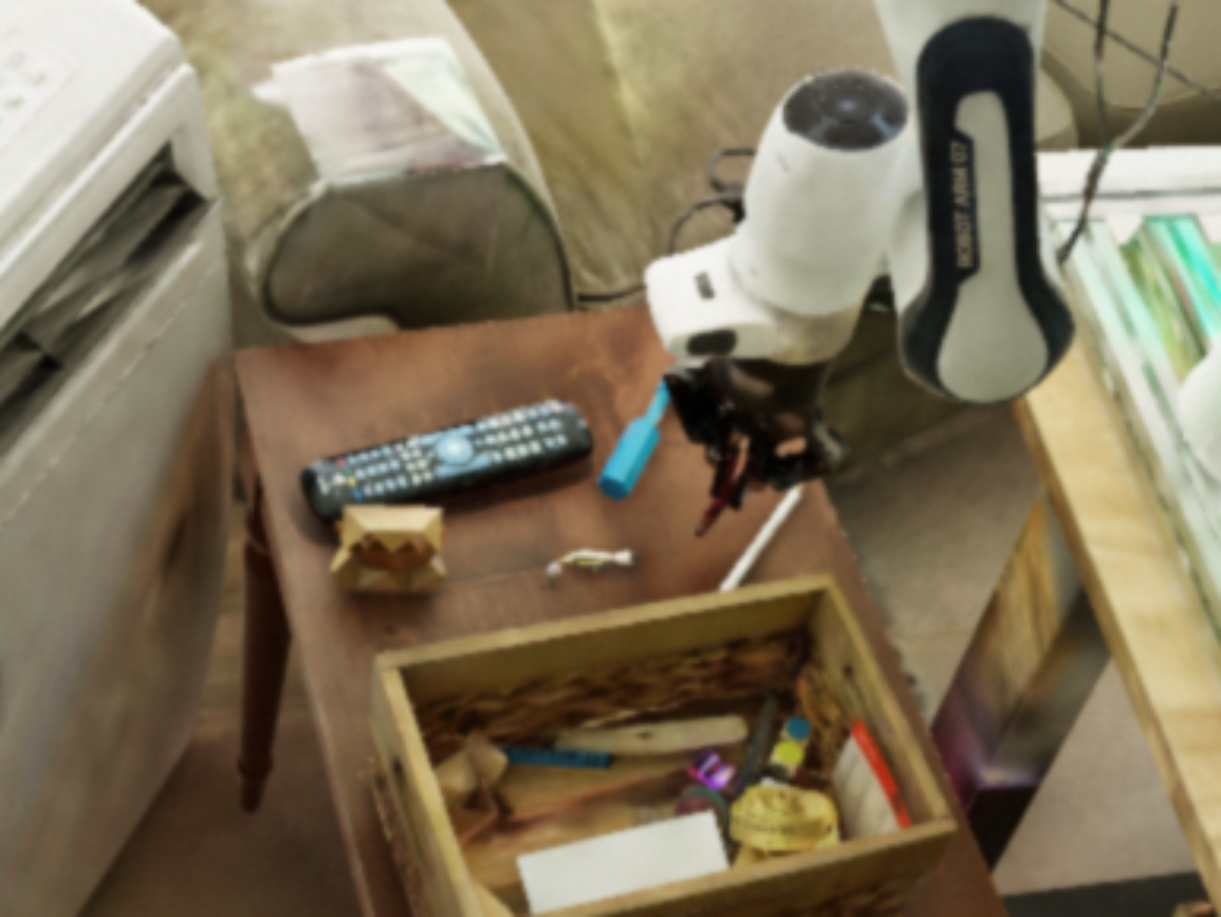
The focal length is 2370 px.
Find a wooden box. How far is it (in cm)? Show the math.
Location: (518, 699)
Opposite edges: (390, 849), (909, 729)
Size in pixels = √((909 − 390)² + (849 − 729)²) = 533 px
Actual size ≈ 31.9 cm
Depth = focal length × actual size ÷ size in pixels = 2370 × 31.9 ÷ 533 = 141.8 cm
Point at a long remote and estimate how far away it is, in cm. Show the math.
Location: (413, 468)
Opposite edges: (304, 500), (588, 428)
Size in pixels = √((588 − 304)² + (500 − 428)²) = 293 px
Actual size ≈ 20.7 cm
Depth = focal length × actual size ÷ size in pixels = 2370 × 20.7 ÷ 293 = 167.4 cm
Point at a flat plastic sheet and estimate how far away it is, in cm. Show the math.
Location: (420, 138)
Opposite edges: (356, 44), (454, 256)
Size in pixels = √((454 − 356)² + (256 − 44)²) = 234 px
Actual size ≈ 16.6 cm
Depth = focal length × actual size ÷ size in pixels = 2370 × 16.6 ÷ 234 = 168.1 cm
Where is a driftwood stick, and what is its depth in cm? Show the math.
Location: (724, 728)
Opposite edges: (551, 748), (748, 729)
Size in pixels = √((748 − 551)² + (748 − 729)²) = 198 px
Actual size ≈ 12.8 cm
Depth = focal length × actual size ÷ size in pixels = 2370 × 12.8 ÷ 198 = 153.2 cm
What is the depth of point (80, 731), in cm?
172.6
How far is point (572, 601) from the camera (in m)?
1.590
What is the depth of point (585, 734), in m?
1.498
